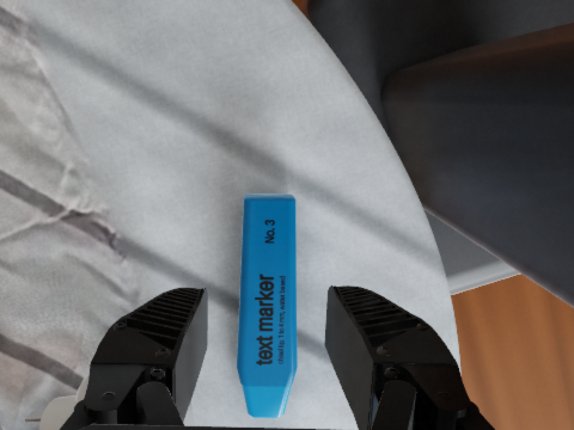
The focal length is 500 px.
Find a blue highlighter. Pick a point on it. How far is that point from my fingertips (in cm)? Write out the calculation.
Where the fingertips would meet: pixel (266, 309), depth ≈ 19.7 cm
Blue highlighter: pixel (267, 344), depth ≈ 21.0 cm
Forward = object depth − fingertip depth = 21.0 − 19.7 = 1.3 cm
Right of the fingertips ≈ 0.1 cm
Down from the fingertips ≈ 1.7 cm
Total distance = √(forward² + right² + down²) = √(1.3² + 0.1² + 1.7²) = 2.1 cm
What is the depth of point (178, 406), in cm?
14.0
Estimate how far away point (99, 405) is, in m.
0.113
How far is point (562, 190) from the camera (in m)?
0.284
